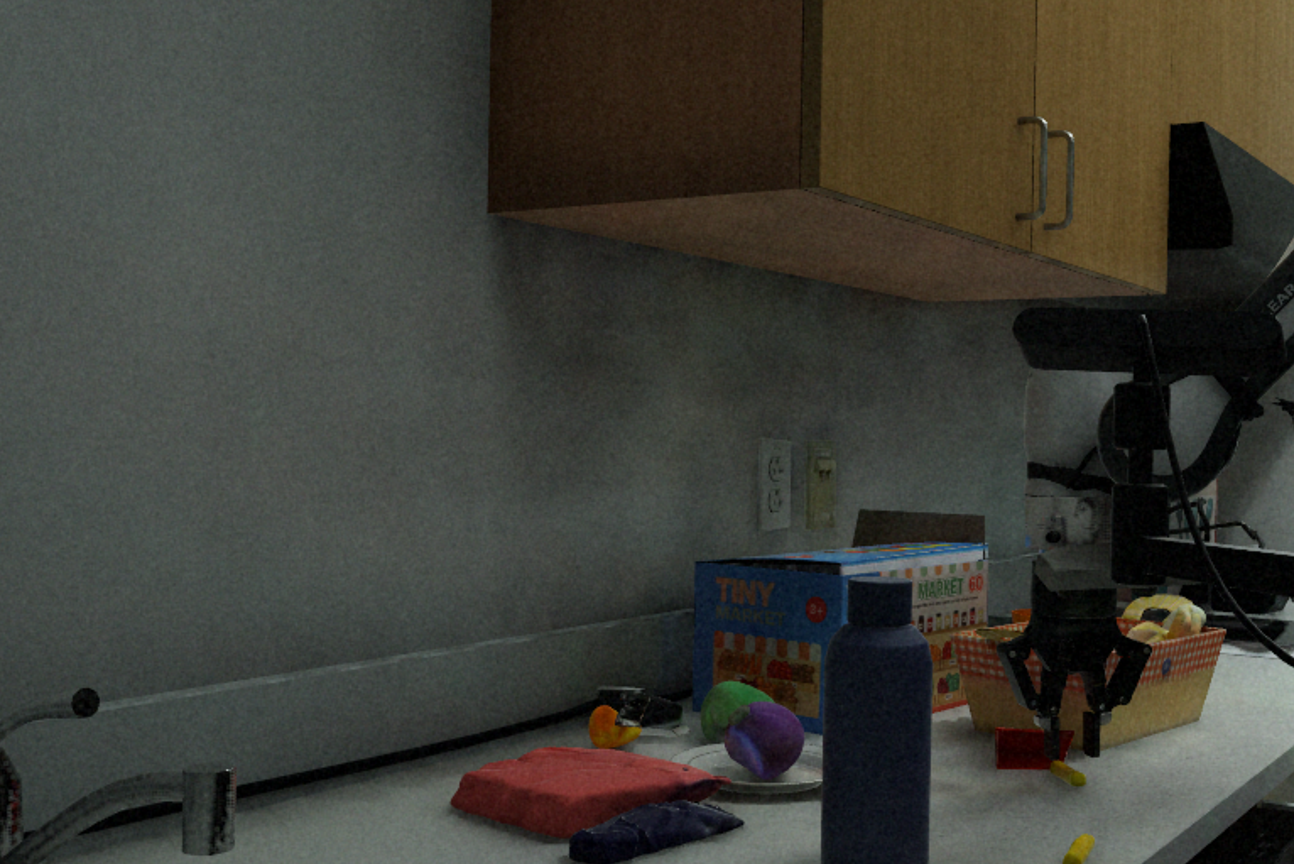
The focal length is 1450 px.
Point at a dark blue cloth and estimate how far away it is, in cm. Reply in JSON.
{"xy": [637, 829], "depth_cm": 100.9}
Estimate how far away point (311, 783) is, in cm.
117.2
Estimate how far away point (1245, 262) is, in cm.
209.4
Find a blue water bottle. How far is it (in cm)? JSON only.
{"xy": [872, 783], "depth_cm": 94.0}
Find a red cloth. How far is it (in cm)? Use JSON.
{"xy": [565, 807], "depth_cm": 103.9}
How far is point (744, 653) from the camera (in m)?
1.494
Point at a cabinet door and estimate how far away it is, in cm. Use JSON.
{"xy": [1087, 65], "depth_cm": 169.8}
